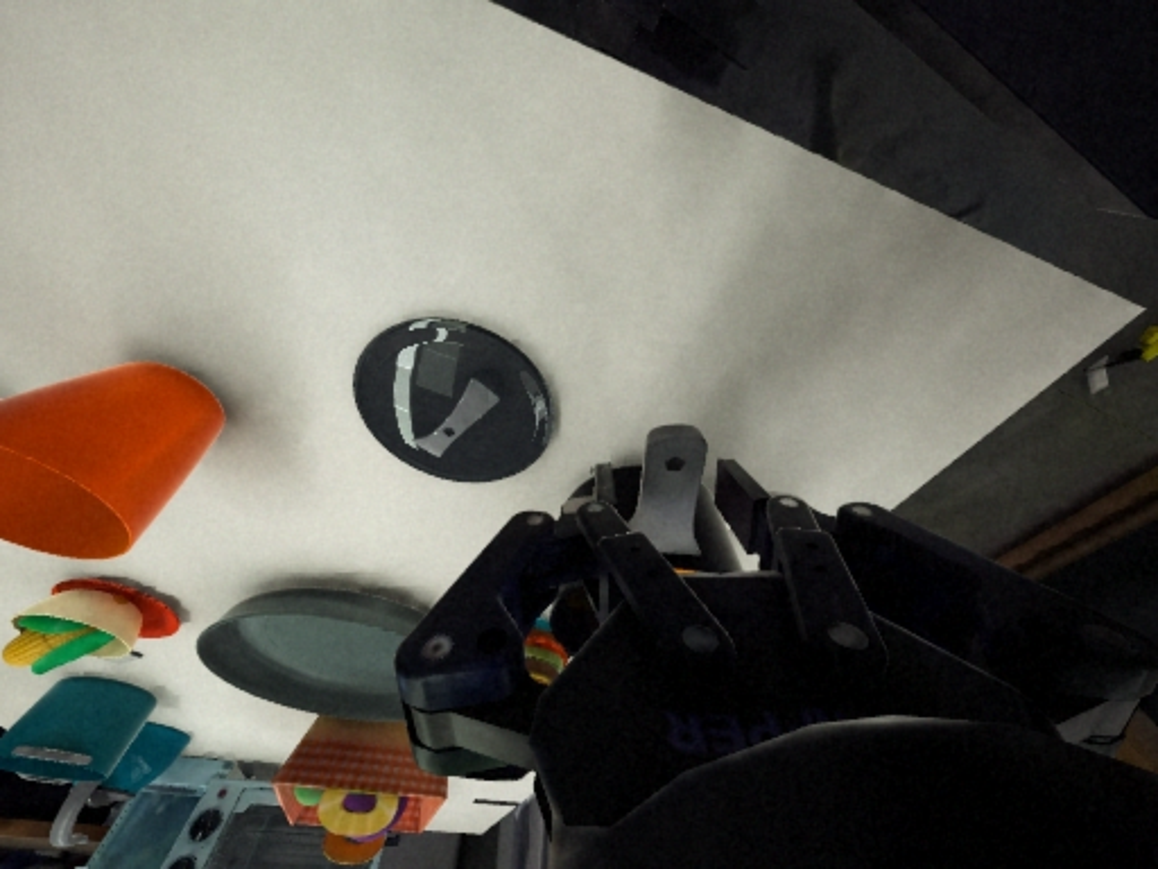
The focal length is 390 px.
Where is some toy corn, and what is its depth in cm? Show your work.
Location: (66, 639)
Edges: (52, 669), (65, 617)
Apparent size = √((65 − 52)² + (669 − 617)²) = 54 px
Physical size ≈ 4.7 cm
Distance from the camera = focal length × physical size / apparent size = 390 × 4.7 / 54 = 33.9 cm
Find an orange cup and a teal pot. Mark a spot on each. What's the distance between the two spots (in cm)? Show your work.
Orange cup: pixel (66, 483), depth ≈ 19.9 cm
Teal pot: pixel (71, 716), depth ≈ 45.4 cm
Difference in the image plane ≈ 44.5 cm
Depth difference = 45.4 − 19.9 = 25.5 cm
Total distance = √(difference in the image plane² + depth difference²) = √(44.5² + 25.5²) = 51.3 cm
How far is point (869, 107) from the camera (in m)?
0.722
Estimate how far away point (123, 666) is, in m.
0.470
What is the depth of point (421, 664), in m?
0.070
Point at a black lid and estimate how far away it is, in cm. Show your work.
Location: (437, 388)
Edges: (355, 367), (551, 432)
Apparent size = √((551 − 355)² + (432 − 367)²) = 206 px
Physical size ≈ 10.8 cm
Distance from the camera = focal length × physical size / apparent size = 390 × 10.8 / 206 = 20.4 cm
